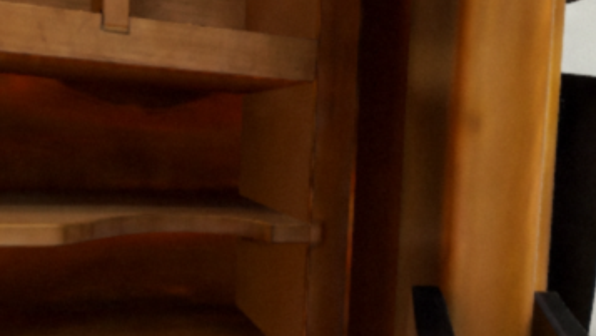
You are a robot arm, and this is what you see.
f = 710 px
### I'd like the distance from the camera to the point at x=521, y=29. Answer in cm. No need to be exact. Leave out the unit.
15

### how far away is the point at x=516, y=30 from the camera in this shot
Answer in cm. No need to be exact. Leave out the unit.
15

### Where along the depth axis is the point at x=277, y=303, counting from the camera? Answer in cm. No need to be exact. Leave out the unit.
35

### Report the point-to-point distance between the point at x=277, y=303 and the point at x=256, y=25. Answer in cm. No need to be exact. Leave out the unit.
15

### which is deeper the point at x=595, y=276 or the point at x=456, y=149
point at x=595, y=276

### Compare the point at x=536, y=57 with the point at x=256, y=25: which one is closer to the camera?
point at x=536, y=57

